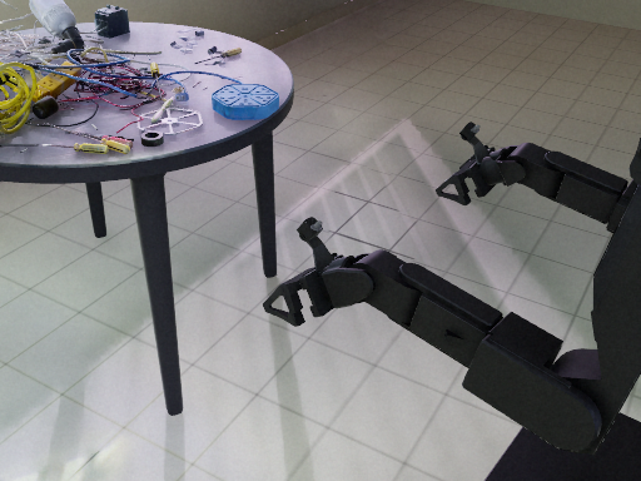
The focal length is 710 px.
Estimate the true distance between the yellow extension cord coil located at 14,83 and the spot at 157,217. (Unit: feet)
It comes to 1.5 feet.
How much distance lies between the blue octagonal power strip located at 225,98 and the spot at 73,129, point to point (feet)?
Around 1.1 feet.
Tell which is farther away: the spot at 622,382 or the black tape roll located at 154,135.
My answer is the black tape roll located at 154,135.
Which has the larger distance to the camera, the blue octagonal power strip located at 225,98 or the spot at 311,288?
It's the blue octagonal power strip located at 225,98.
Less than 2 feet between the lens and the yellow extension cord coil located at 14,83?
no
Find the distance between the spot at 103,169 and the camera. (Unit: feet)
I'd say 4.5 feet.
Say how far the black tape roll located at 154,135 is from the spot at 103,169. (Unit: feet)
About 0.5 feet.
Check which of the spot at 416,331 and the spot at 157,217 is farther from the camera.
The spot at 157,217.
